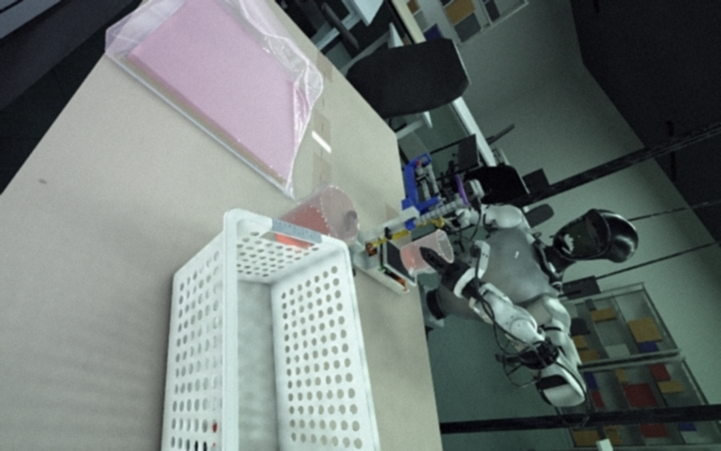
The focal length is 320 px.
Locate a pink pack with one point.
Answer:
[243, 50]

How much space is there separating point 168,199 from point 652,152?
5.514ft

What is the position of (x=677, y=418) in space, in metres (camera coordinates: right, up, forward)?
(0.935, -0.569, 0.954)

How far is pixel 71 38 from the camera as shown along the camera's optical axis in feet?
3.43

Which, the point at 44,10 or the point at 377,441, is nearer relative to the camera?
the point at 377,441

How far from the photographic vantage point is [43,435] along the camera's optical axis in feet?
0.84

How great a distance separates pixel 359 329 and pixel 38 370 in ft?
0.96

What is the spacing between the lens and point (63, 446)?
0.26 meters

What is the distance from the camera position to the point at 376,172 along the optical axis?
0.97m

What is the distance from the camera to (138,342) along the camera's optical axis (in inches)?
13.01

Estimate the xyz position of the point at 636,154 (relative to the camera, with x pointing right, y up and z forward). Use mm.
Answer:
(1135, 292, 1331)

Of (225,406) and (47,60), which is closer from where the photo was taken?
(225,406)

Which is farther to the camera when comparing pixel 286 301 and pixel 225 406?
pixel 286 301

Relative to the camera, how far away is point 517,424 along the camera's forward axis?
1195 millimetres

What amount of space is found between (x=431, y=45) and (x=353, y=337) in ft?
5.16

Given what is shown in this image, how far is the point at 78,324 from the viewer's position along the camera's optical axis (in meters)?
0.30

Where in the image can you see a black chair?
(421, 67)

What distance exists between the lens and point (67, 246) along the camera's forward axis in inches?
12.33

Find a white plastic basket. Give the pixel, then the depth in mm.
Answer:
(219,339), 281 mm

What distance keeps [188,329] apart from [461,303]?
73.4cm
